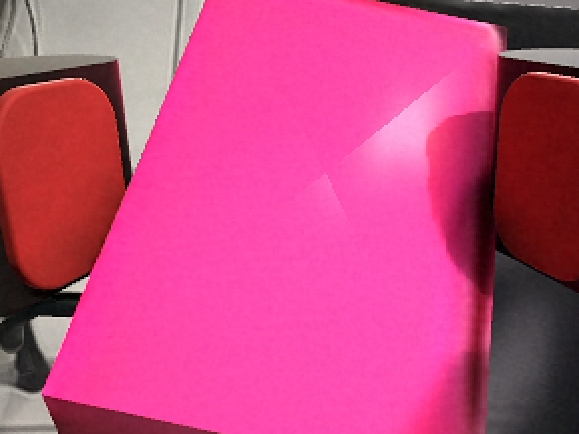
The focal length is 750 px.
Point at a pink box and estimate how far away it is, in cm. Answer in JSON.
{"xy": [362, 167], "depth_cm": 15.6}
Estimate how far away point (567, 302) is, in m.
0.36
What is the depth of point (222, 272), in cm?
13.6
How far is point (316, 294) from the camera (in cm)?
13.7
